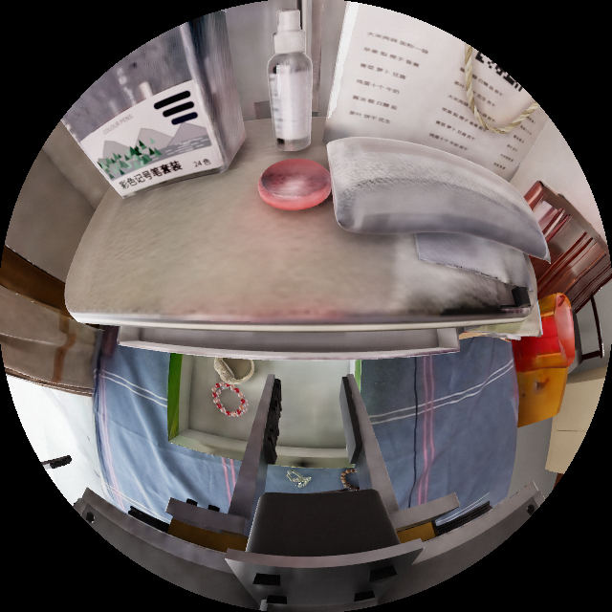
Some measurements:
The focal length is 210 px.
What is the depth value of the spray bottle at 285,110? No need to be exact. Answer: Approx. 11 centimetres
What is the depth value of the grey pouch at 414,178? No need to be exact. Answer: Approx. 10 centimetres
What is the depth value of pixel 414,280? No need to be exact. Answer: Approx. 11 centimetres
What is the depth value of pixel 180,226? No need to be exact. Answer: Approx. 13 centimetres
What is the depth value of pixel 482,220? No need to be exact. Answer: Approx. 10 centimetres
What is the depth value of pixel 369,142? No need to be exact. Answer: Approx. 11 centimetres
